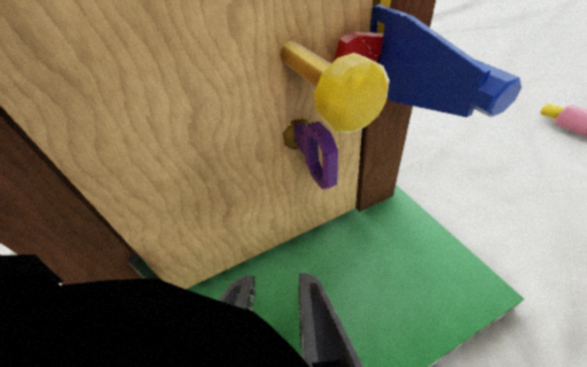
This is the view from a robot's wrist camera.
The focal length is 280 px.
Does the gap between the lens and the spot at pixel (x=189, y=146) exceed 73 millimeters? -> Yes.
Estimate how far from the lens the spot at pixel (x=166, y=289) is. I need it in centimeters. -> 1.6 centimeters.
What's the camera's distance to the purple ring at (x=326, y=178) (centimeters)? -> 14.0 centimeters.
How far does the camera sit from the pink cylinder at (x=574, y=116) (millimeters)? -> 295 millimeters.
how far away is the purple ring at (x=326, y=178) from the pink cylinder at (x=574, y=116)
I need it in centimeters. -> 32.3 centimeters.
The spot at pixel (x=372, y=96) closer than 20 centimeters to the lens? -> Yes.
